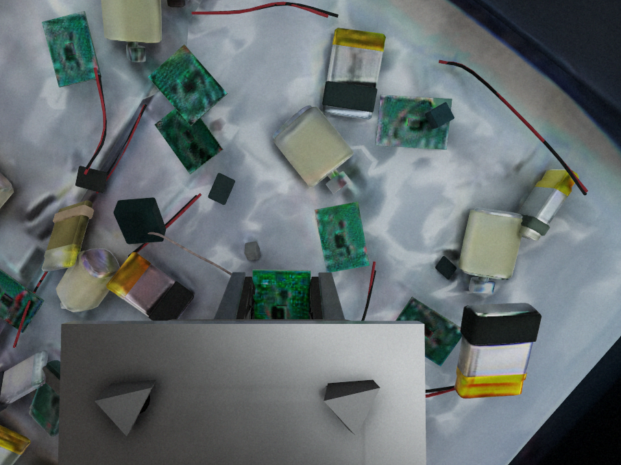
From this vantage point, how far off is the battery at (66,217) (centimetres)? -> The camera is 19.4 centimeters from the battery at (66,217).
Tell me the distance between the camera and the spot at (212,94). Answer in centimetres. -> It's 19.4 centimeters away.
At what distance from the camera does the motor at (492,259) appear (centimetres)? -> About 18.7 centimeters.
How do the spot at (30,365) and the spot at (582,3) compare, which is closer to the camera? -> Looks like the spot at (582,3).
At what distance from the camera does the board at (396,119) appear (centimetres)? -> It's roughly 19.1 centimeters from the lens.
